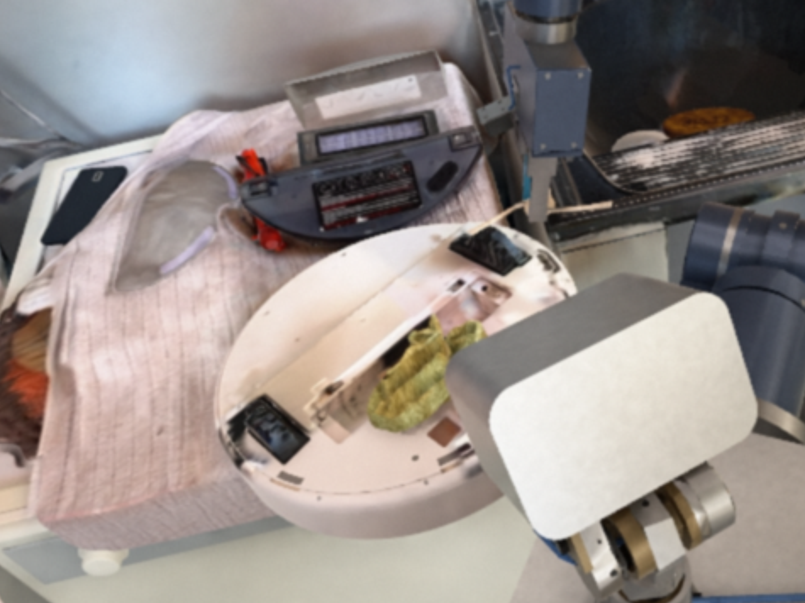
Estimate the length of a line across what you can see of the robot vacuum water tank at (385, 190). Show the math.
Actual size: about 26.0 cm
Opposite edges: (261, 221), (474, 169)
Size in pixels = sqrt((474 - 261)^2 + (221 - 169)^2) = 219 px
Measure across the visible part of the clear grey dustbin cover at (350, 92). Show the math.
Actual size: about 21.0 cm
Opposite edges: (293, 107), (445, 69)
Size in pixels = sqrt((445 - 293)^2 + (107 - 69)^2) = 157 px
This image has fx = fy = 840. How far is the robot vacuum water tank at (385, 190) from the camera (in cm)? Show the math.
Depth = focal length * actual size / size in pixels = 840 * 26.0 / 219 = 99.7 cm
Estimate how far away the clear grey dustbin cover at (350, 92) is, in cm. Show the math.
Depth = focal length * actual size / size in pixels = 840 * 21.0 / 157 = 112.4 cm
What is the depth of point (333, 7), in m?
1.204
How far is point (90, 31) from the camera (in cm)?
116.6
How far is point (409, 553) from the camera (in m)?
1.011
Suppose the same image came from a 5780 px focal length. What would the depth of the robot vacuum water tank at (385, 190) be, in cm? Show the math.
Depth = focal length * actual size / size in pixels = 5780 * 26.0 / 219 = 686.2 cm
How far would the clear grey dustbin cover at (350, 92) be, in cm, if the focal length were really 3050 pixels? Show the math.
Depth = focal length * actual size / size in pixels = 3050 * 21.0 / 157 = 408.0 cm
